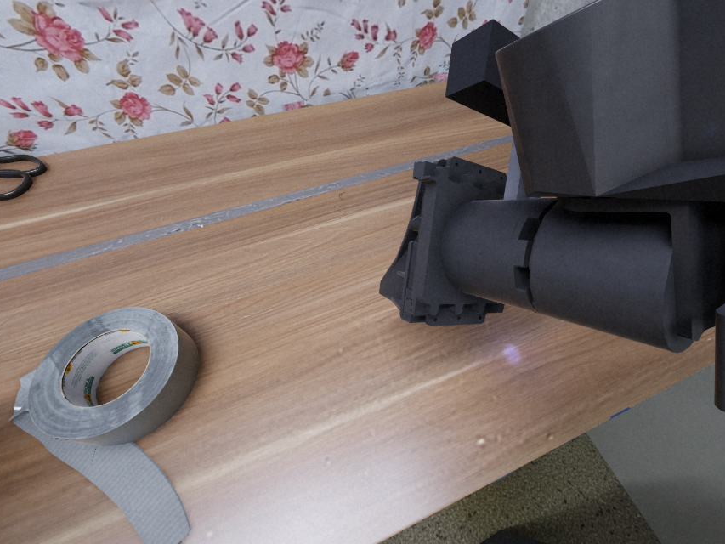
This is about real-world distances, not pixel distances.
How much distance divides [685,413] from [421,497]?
836 millimetres

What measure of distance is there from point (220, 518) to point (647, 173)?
0.402m

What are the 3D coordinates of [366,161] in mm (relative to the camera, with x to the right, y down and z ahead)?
(12, -205, 600)

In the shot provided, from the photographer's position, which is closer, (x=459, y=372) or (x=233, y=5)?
(x=459, y=372)

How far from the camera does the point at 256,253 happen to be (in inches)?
19.20

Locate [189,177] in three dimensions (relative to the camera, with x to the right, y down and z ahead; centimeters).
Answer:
(-29.3, -16.4, 58.7)

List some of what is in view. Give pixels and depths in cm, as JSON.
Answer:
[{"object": "grey duct tape", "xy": [125, 420], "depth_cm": 32.1}]

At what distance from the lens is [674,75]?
72mm

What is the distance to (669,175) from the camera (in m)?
0.079

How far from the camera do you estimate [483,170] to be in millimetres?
195

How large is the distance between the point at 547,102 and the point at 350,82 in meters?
0.738

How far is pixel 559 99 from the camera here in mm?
86

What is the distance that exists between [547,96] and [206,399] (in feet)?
1.344

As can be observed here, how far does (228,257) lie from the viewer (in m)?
0.485

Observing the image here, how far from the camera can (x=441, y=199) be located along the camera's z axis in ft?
0.578

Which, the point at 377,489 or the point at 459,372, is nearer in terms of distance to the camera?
the point at 377,489

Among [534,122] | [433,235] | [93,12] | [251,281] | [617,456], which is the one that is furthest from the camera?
[617,456]

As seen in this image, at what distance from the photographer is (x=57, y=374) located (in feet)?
1.146
